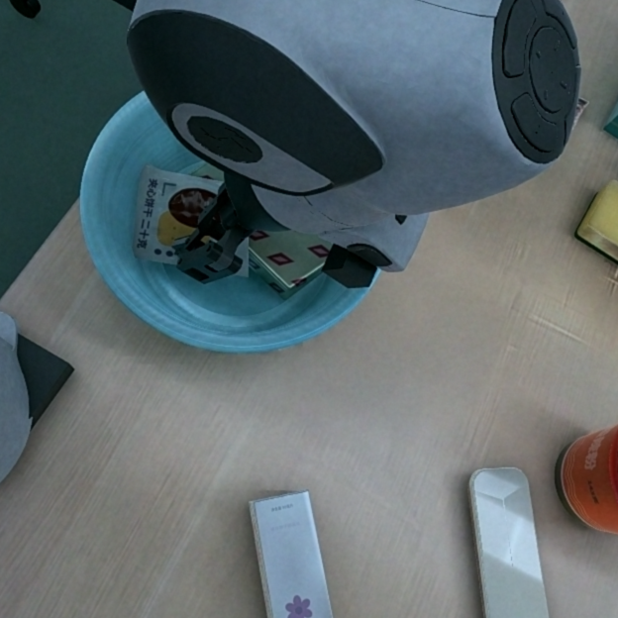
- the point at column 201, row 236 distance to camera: 46 cm.
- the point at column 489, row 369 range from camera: 57 cm.
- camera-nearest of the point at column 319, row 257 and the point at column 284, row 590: The point at column 284, row 590.
